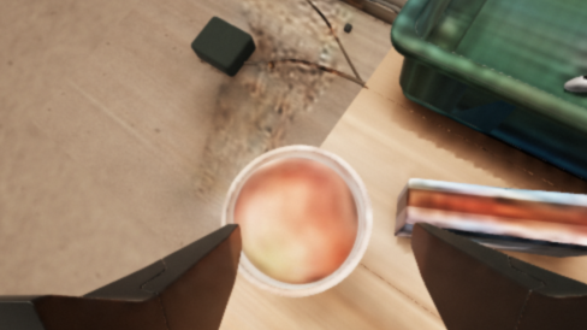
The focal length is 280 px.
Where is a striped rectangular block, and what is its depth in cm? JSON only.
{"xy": [575, 233], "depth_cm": 19.6}
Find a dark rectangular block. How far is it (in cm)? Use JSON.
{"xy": [220, 41], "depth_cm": 83.9}
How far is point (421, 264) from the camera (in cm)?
10.0
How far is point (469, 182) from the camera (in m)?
0.265
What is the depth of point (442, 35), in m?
0.288
